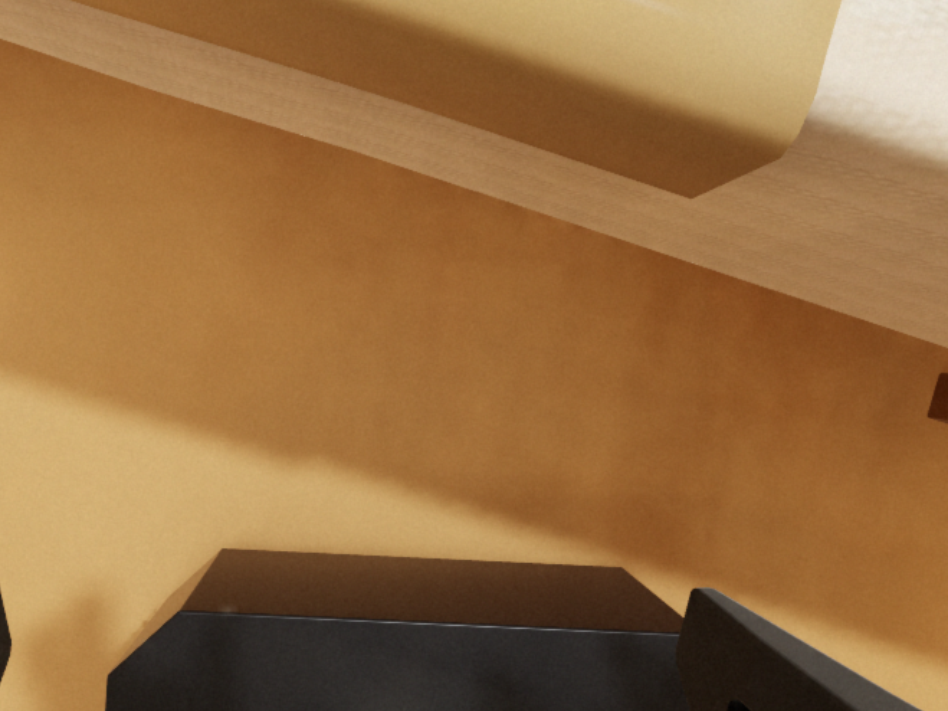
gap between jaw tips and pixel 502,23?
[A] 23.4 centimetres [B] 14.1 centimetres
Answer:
[B]
